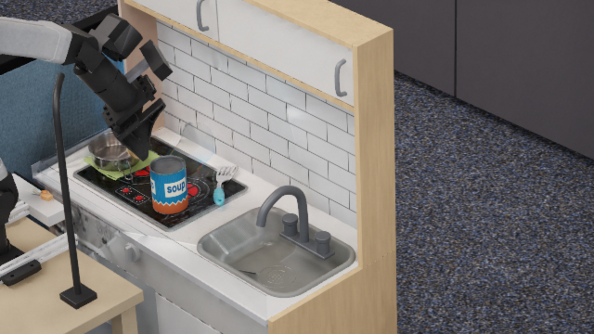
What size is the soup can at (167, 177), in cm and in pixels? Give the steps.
True span ~ 10.3 cm
Edges: (166, 155), (171, 214)
Span in pixels = sqrt((171 - 166)**2 + (214 - 155)**2) = 59 px
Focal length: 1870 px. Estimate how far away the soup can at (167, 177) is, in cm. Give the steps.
Distance from the camera = focal length * true span / span in pixels = 1870 * 10.3 / 59 = 326.5 cm
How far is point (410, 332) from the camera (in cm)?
384.7
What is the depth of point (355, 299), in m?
3.143
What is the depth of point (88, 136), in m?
3.450
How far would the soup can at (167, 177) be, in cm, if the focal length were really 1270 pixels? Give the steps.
Distance from the camera = focal length * true span / span in pixels = 1270 * 10.3 / 59 = 221.7 cm
